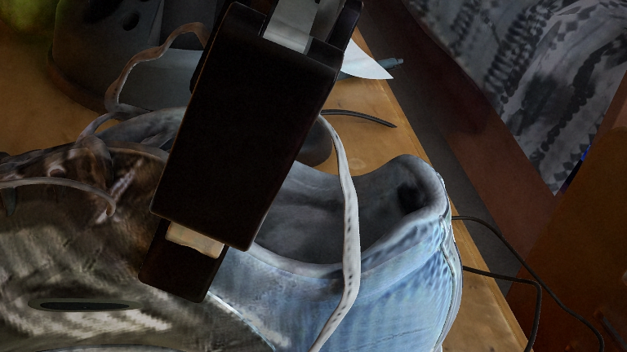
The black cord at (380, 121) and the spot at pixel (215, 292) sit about 0.38 m from each other.
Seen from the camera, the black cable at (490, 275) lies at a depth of 0.45 m.
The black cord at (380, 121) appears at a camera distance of 0.60 m.
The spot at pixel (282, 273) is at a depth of 0.23 m.
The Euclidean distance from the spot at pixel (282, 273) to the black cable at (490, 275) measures 0.25 m.
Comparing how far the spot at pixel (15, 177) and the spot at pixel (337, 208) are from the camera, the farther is the spot at pixel (337, 208).
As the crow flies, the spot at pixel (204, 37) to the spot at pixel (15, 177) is 0.08 m.
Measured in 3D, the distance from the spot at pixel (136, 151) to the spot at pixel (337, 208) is 0.09 m.
